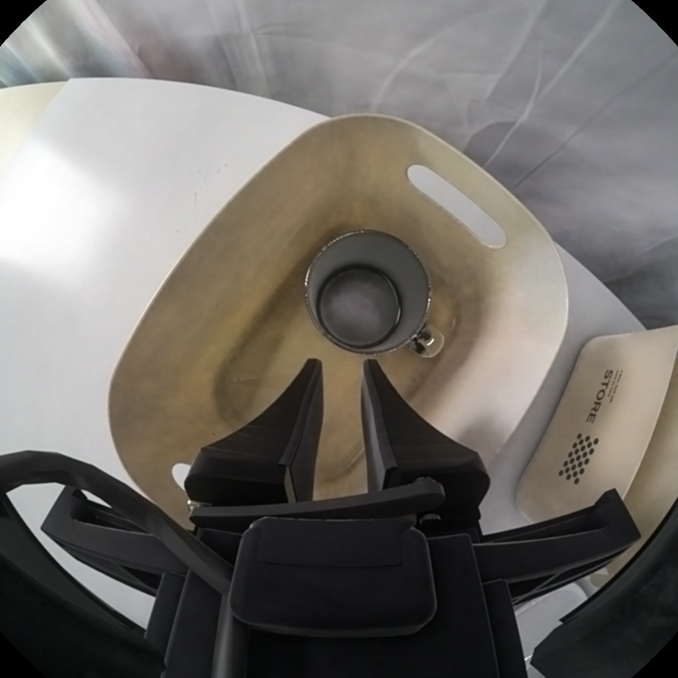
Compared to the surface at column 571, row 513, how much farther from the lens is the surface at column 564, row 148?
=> 0.159 m
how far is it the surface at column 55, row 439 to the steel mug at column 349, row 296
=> 0.409 m
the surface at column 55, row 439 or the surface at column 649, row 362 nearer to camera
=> the surface at column 649, row 362
